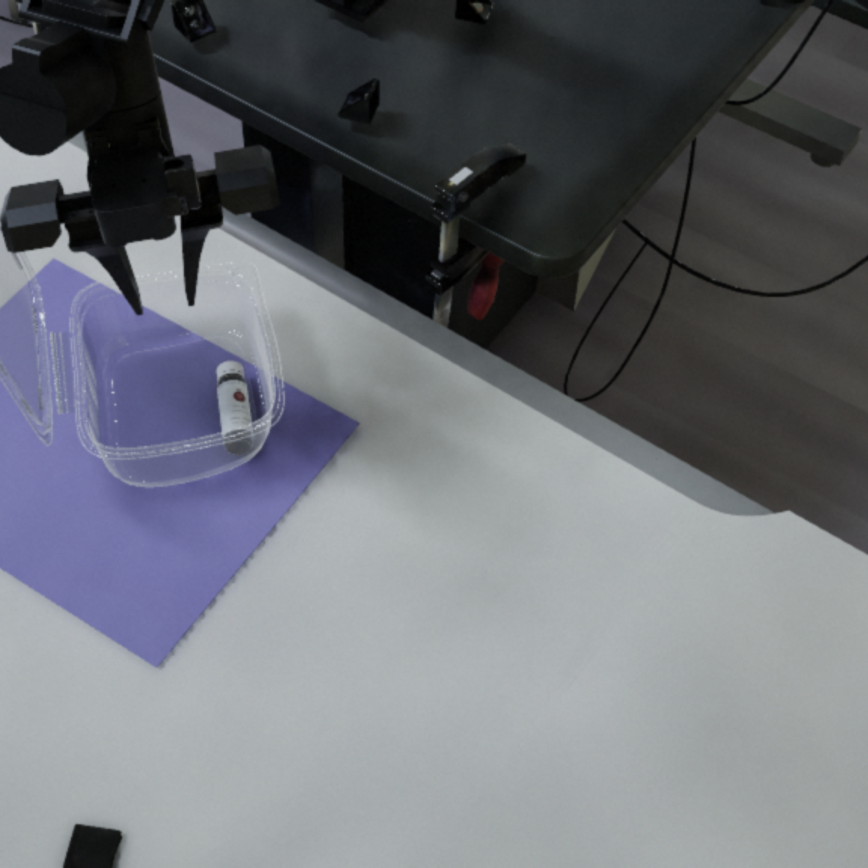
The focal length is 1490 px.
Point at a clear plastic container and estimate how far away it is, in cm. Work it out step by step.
Position in the image: (160, 428)
Endpoints: (55, 393), (280, 362)
Span in pixels = sqrt((280 - 55)^2 + (393 - 362)^2) = 227 px
Physical span ≈ 17.3 cm
Depth = focal length * physical span / span in pixels = 1490 * 17.3 / 227 = 113.6 cm
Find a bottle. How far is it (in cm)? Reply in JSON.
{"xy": [234, 398], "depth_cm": 118.0}
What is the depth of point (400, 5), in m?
1.42
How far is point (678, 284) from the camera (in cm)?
224.3
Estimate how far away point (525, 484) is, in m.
1.16
